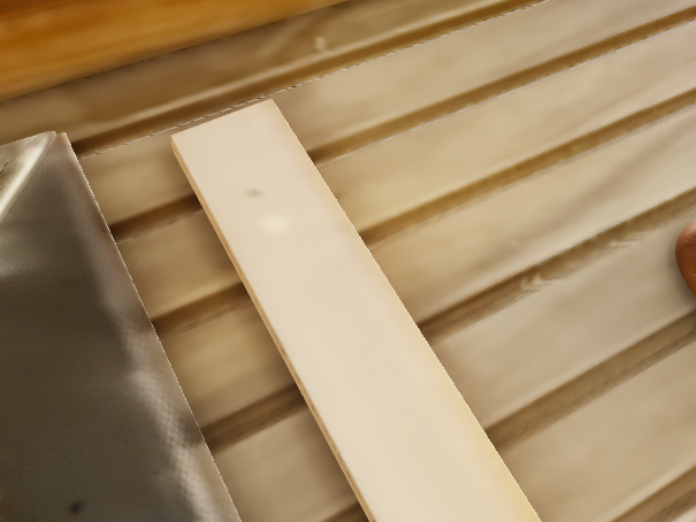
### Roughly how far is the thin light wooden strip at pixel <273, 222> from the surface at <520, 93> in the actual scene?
About 91 mm

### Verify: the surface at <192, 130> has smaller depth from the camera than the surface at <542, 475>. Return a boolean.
False

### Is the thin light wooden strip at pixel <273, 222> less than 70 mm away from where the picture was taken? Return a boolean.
False

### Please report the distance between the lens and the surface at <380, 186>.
About 192 mm

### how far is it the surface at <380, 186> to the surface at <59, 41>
About 95 mm

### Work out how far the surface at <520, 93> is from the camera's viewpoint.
About 214 mm

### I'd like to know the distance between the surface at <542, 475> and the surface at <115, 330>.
About 101 mm

